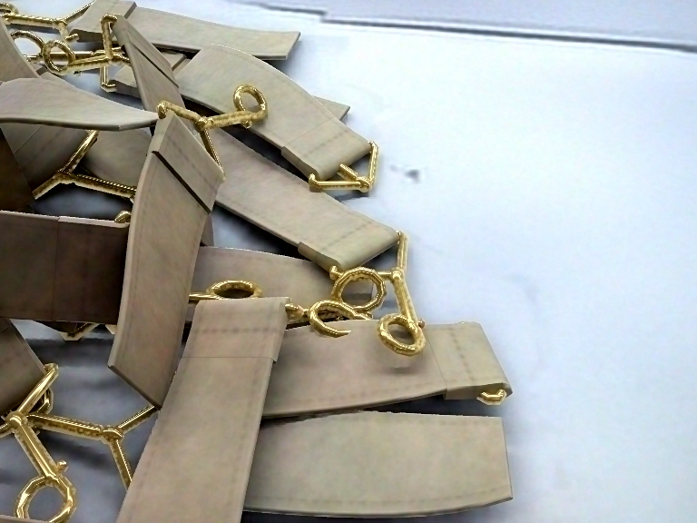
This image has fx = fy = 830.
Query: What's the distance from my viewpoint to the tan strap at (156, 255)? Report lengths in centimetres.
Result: 27.0 cm
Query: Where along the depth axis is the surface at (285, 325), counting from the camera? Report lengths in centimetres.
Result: 26.3 cm
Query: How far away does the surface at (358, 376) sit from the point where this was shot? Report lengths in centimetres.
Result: 26.5 cm
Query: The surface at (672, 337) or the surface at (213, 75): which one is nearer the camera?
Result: the surface at (672, 337)
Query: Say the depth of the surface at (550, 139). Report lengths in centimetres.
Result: 37.1 cm
